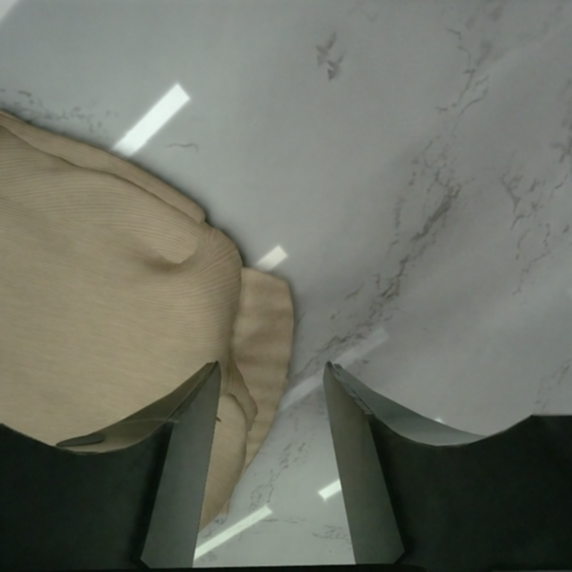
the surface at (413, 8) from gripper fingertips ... 137 millimetres
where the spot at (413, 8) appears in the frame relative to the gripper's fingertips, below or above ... above
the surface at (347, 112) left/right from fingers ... right: 30 millimetres
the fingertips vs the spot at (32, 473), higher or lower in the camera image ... higher
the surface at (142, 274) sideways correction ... left: 52 millimetres
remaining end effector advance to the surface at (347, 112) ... 54 millimetres
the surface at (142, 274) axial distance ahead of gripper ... 24 millimetres
